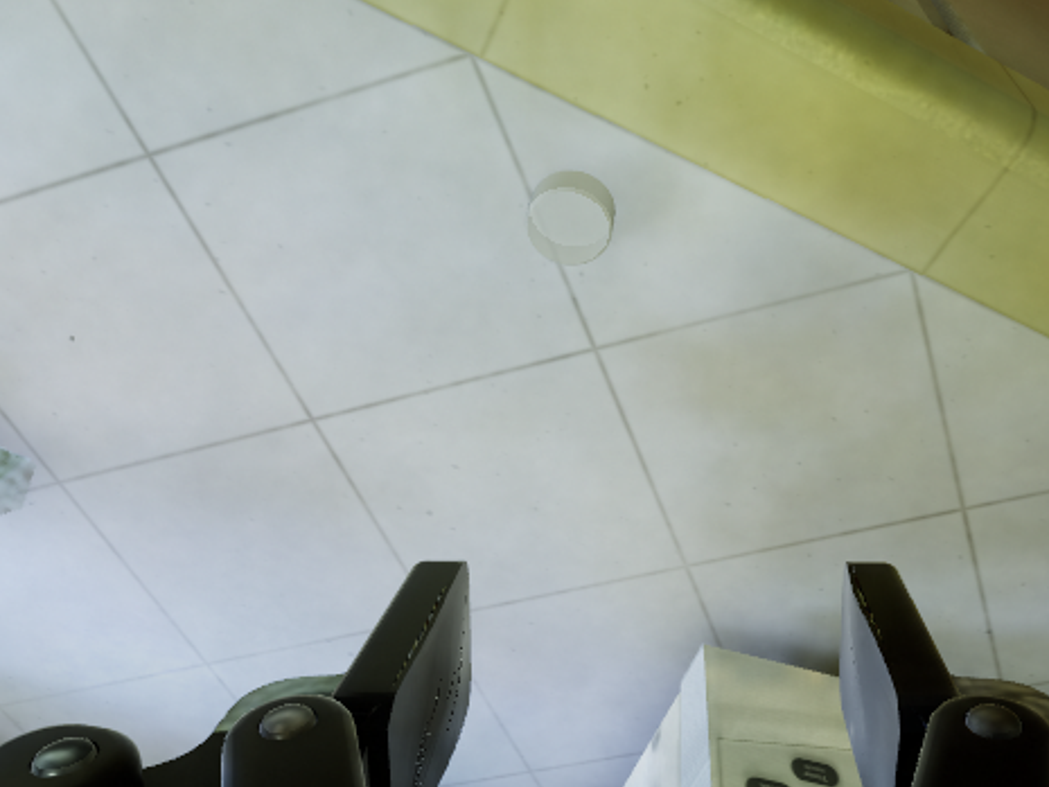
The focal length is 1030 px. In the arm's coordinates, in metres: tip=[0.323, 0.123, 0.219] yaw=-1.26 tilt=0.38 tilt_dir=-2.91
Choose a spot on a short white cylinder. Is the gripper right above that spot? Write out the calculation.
Short white cylinder: pixel (576, 233)
Spot straight below the gripper: (676, 114)
Error right in the image ≈ -0.031 m
Error up in the image ≈ -0.033 m
Image right, in the arm's axes = (cos(yaw), sin(yaw)) = (cos(-1.26), sin(-1.26)) = (0.306, -0.952)
Image up, in the arm's axes = (-sin(yaw), cos(yaw)) = (0.952, 0.306)
Move = error right × image right + error up × image up = -0.031 × (0.306, -0.952) + (-0.033) × (0.952, 0.306) = (-0.041, 0.019) m
New position = tip + move = (0.323, 0.123) + (-0.041, 0.019) = (0.282, 0.142) m
Length of the move = √((-0.041)² + 0.019²) = 0.045 m
Lined up (within 0.02 m)? 0.045 ≥ 0.02, so no
